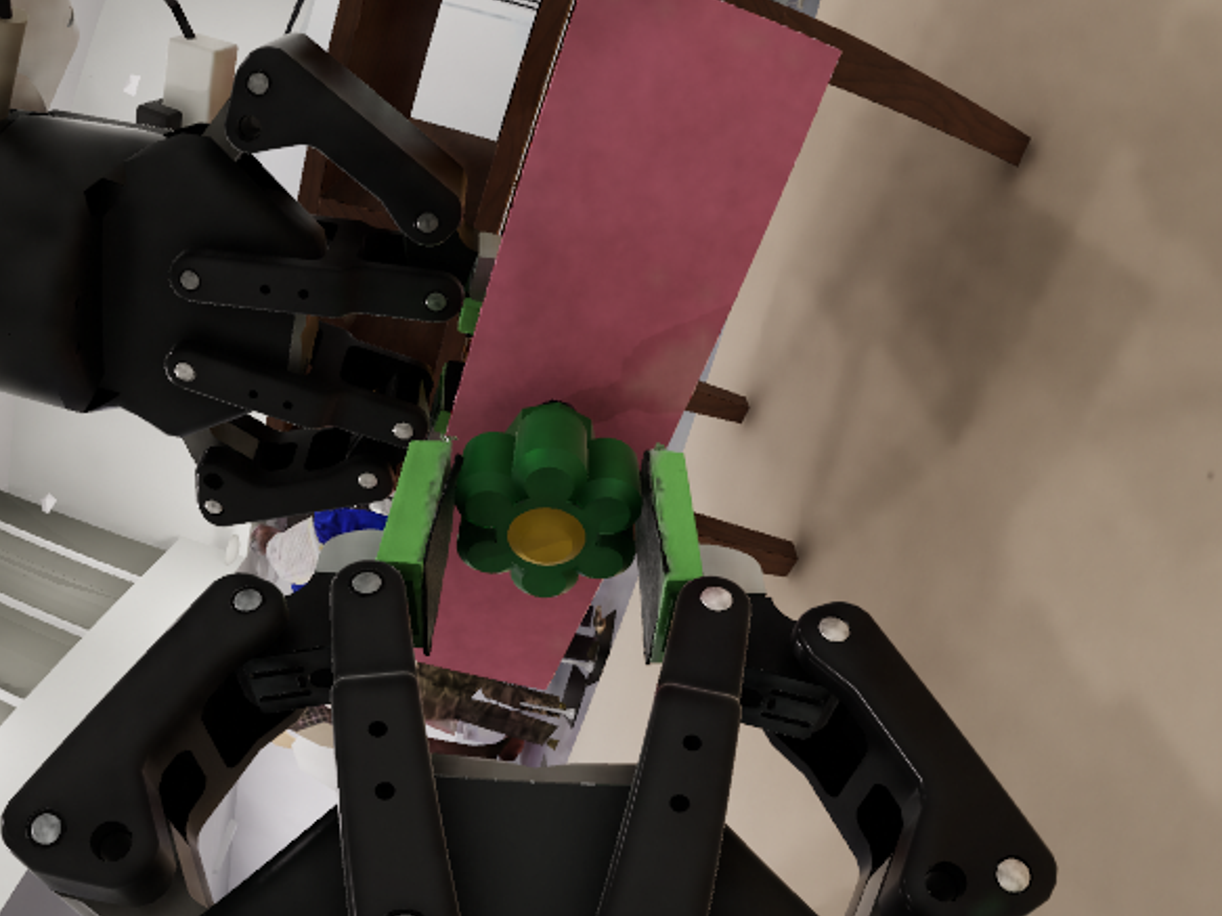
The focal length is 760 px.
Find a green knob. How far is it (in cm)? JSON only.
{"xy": [552, 485], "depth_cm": 13.7}
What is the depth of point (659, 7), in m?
0.132
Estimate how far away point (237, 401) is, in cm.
17.5
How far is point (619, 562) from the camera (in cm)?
14.7
